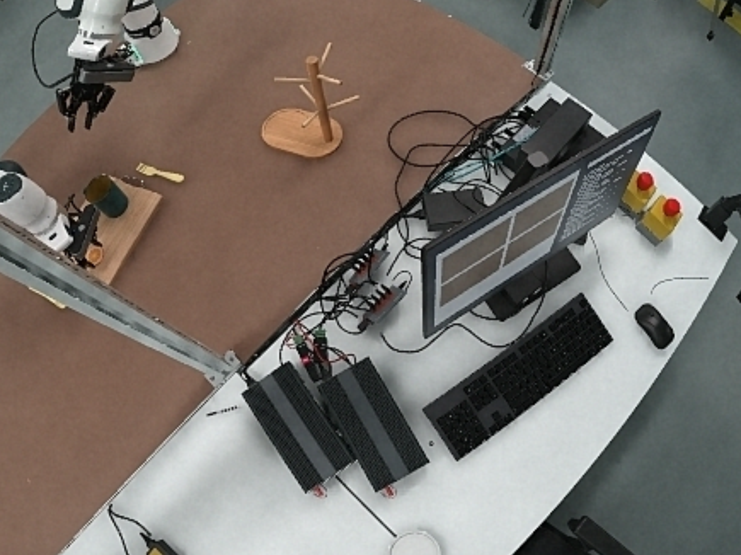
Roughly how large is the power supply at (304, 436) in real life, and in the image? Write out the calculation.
Actual size ≈ 24.3 cm
Opposite edges: (264, 376), (331, 477)
Size in the image = √((331 − 264)² + (477 − 376)²) = 121 px
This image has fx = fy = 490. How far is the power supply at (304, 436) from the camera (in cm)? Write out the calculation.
Distance = focal length × actual size ÷ size in the image = 490 × 24.3 ÷ 121 = 98.4 cm
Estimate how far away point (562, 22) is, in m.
0.909
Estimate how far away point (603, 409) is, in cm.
91.9
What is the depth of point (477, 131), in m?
1.090
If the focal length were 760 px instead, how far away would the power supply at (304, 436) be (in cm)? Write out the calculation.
Distance = focal length × actual size ÷ size in the image = 760 × 24.3 ÷ 121 = 152.6 cm
